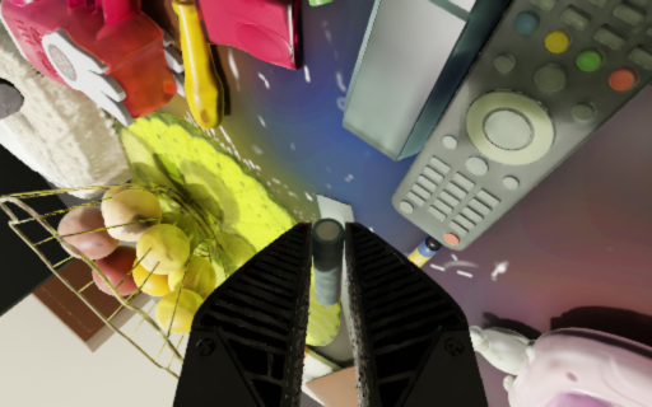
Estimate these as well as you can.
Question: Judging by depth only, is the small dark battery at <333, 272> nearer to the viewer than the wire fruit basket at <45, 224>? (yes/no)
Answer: yes

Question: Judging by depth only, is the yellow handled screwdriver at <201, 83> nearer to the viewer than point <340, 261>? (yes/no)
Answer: no

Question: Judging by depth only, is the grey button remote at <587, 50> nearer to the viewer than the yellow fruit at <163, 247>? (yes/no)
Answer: yes

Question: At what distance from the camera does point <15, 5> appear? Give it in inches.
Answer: approx. 11.4 inches

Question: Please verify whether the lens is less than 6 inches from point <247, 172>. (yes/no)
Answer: no

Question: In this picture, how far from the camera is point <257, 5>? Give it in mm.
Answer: approx. 220 millimeters

